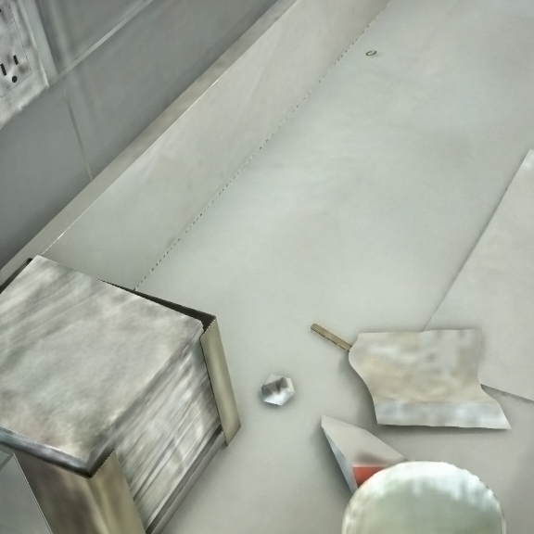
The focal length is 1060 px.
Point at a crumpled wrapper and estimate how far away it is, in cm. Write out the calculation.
Pixel: (282, 387)
Edge pixels: (262, 386), (293, 394)
Apparent span = √((293 - 262)² + (394 - 386)²) = 32 px
Physical span ≈ 2.5 cm
Depth = focal length · physical span / apparent span = 1060 · 2.5 / 32 = 82.8 cm
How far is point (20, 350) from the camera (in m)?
0.67
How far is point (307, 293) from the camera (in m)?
0.87
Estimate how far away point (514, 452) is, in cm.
73.8
